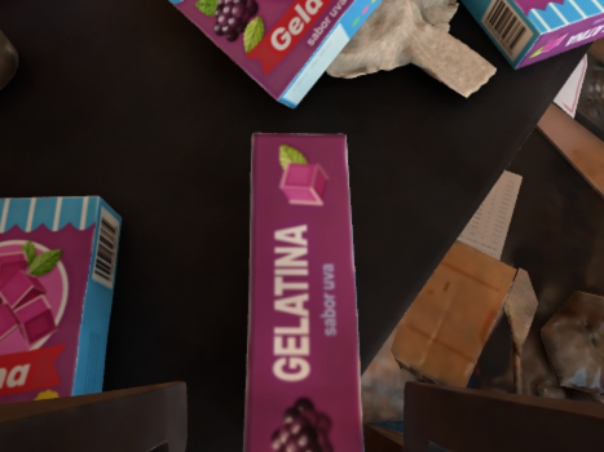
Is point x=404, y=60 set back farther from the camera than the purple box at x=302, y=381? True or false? True.
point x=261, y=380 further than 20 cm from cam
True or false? False.
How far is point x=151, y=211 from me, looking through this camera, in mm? I'd say 200 mm.
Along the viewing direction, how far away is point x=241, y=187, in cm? Roughly 20.6 cm from the viewpoint.
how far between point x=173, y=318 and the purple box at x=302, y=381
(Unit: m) ~0.107 m
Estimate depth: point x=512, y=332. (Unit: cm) Point x=512, y=332 sits about 46.3 cm away.
